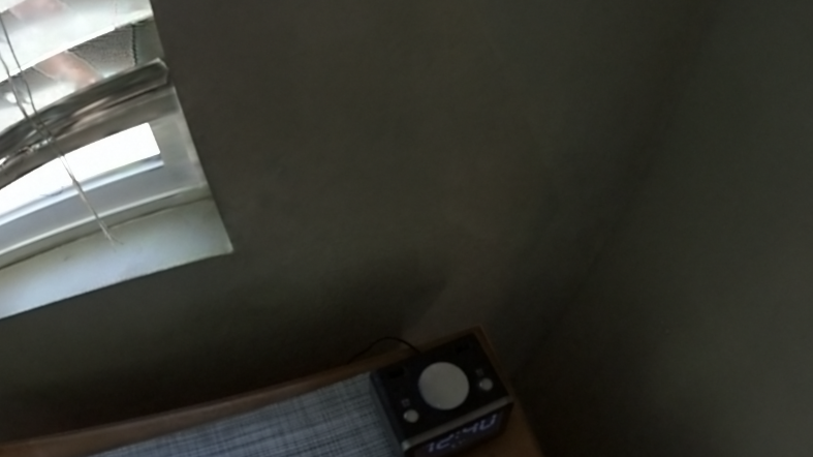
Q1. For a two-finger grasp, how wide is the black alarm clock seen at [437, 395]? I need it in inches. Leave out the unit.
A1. 4.0

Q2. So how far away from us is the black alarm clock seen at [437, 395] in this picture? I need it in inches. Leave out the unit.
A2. 12.2

